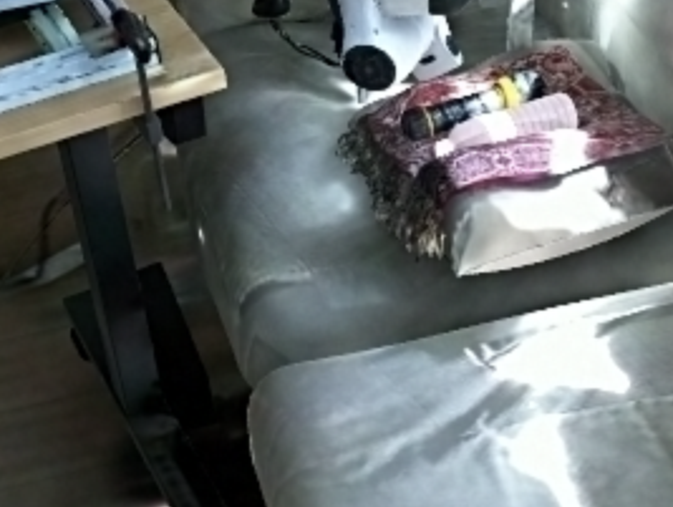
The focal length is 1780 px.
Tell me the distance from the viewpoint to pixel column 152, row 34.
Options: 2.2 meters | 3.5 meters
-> 2.2 meters
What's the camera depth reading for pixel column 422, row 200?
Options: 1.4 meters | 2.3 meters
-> 2.3 meters
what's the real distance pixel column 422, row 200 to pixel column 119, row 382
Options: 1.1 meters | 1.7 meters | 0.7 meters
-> 0.7 meters
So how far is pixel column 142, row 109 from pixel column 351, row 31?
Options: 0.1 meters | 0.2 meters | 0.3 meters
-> 0.3 meters
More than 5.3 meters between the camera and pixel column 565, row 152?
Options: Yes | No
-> No
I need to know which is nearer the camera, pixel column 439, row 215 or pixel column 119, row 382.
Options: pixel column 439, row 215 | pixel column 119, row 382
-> pixel column 439, row 215
